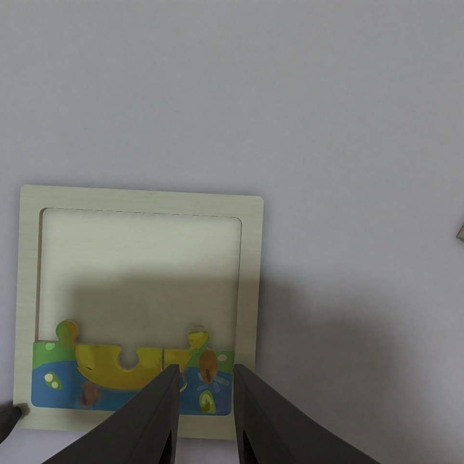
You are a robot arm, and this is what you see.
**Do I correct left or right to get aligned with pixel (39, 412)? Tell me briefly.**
The answer is left.

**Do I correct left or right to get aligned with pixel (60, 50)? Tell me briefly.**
The answer is left.

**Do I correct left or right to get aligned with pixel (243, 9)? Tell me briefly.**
The answer is right.

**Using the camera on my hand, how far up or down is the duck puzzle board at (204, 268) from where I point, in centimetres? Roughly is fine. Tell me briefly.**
The duck puzzle board is 3 cm up.

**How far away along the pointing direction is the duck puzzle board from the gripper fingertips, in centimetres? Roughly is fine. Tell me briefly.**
The duck puzzle board: 3 cm.

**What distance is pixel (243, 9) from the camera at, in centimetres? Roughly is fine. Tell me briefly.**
Roughly 9 cm.

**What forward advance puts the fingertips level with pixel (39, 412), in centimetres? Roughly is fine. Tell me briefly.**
Estimated 3 cm.

